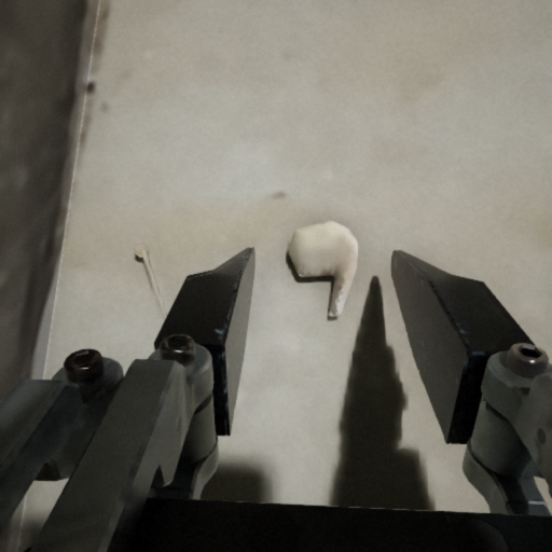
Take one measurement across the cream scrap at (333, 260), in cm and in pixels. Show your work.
True size ≈ 1.7 cm
Opposite edges: (312, 276), (357, 242)
Apparent size = √((357 − 312)² + (276 − 242)²) = 56 px
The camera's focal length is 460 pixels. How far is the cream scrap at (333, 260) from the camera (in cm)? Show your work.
Depth = focal length × true size / apparent size = 460 × 1.7 / 56 = 14.0 cm
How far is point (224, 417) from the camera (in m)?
0.083
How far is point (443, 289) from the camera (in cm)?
9.4
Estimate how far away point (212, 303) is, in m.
0.088
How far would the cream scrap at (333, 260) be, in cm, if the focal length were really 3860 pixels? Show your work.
Depth = focal length × true size / apparent size = 3860 × 1.7 / 56 = 117.2 cm
